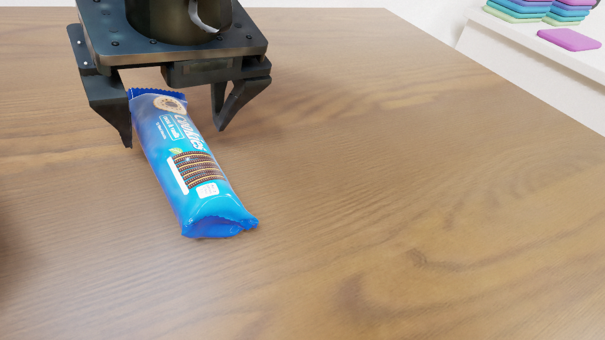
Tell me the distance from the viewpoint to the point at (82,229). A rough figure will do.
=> 26 cm.
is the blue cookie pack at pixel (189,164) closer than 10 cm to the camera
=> No.
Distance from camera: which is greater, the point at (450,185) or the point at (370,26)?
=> The point at (370,26).
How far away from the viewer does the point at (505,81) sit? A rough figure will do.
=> 62 cm.
